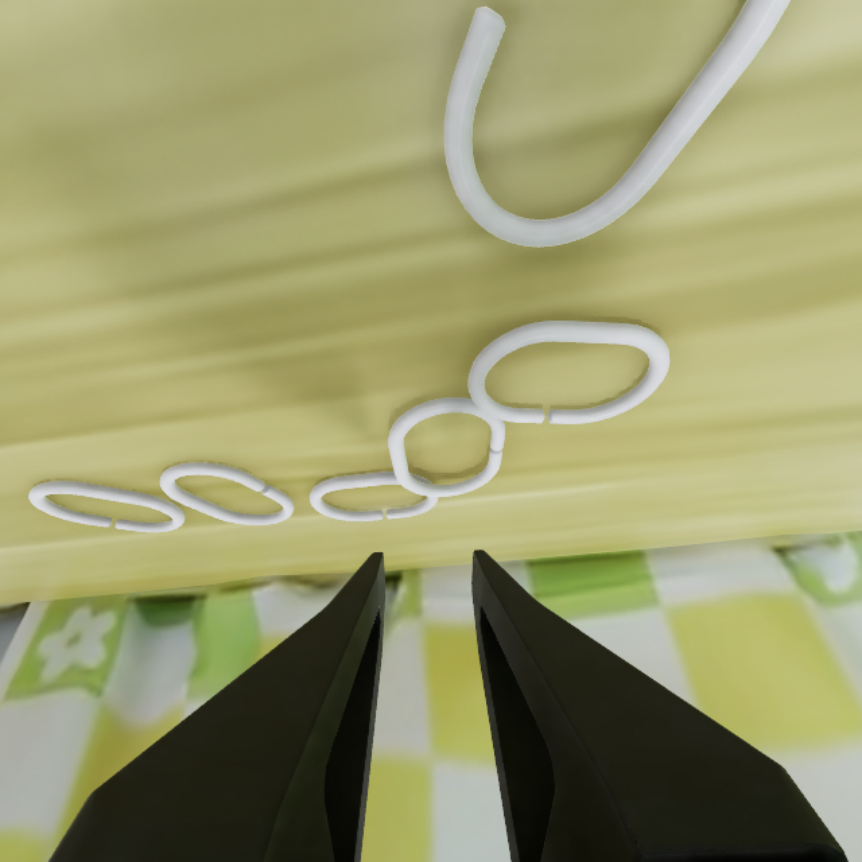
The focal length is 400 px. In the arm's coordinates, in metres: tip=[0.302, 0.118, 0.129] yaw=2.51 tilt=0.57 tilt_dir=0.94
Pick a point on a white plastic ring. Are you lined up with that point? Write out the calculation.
White plastic ring: pixel (463, 407)
Where the gripper would land: (424, 436)
Offset right in the picture ≈ 0.011 m
Offset up in the picture ≈ 0.022 m
Picture right, in the arm's axes = (cos(yaw), sin(yaw)) = (cos(2.51), sin(2.51)) = (-0.807, 0.590)
Picture up, in the arm's axes = (-sin(yaw), cos(yaw)) = (-0.590, -0.807)
Move = offset right × picture right + offset up × picture up = 0.011 × (-0.807, 0.590) + 0.022 × (-0.590, -0.807) = (-0.022, -0.011) m
Target = tip + move = (0.302, 0.118) + (-0.022, -0.011) = (0.280, 0.107) m
Length of the move = √((-0.022)² + (-0.011)²) = 0.025 m
Lined up (within 0.02 m)? 0.025 ≥ 0.02, so no
